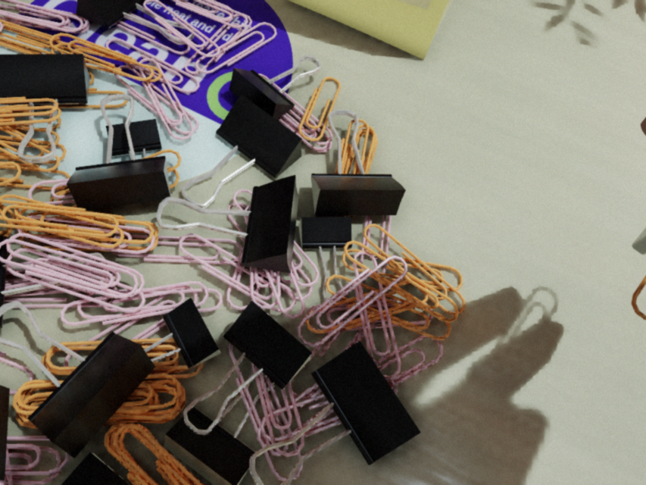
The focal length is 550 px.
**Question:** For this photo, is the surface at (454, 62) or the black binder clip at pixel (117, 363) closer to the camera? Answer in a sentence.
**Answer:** The black binder clip at pixel (117, 363) is nearer.

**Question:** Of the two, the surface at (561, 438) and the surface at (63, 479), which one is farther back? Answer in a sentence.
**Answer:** The surface at (561, 438) lies farther out.

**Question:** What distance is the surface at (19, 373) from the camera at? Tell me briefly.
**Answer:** Close to 16.8cm.

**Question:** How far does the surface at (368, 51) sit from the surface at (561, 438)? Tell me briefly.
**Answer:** Approximately 18.5cm.

